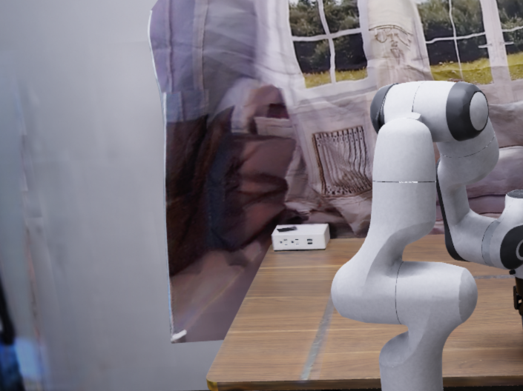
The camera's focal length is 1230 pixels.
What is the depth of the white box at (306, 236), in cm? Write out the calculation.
True size ≈ 15.4 cm
Opposite edges: (271, 238), (330, 236)
Size in pixels = √((330 − 271)² + (238 − 236)²) = 59 px
Depth = focal length × true size ÷ size in pixels = 1230 × 15.4 ÷ 59 = 321.1 cm
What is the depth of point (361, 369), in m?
2.585
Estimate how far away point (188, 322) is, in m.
3.335
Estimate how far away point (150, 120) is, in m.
4.000
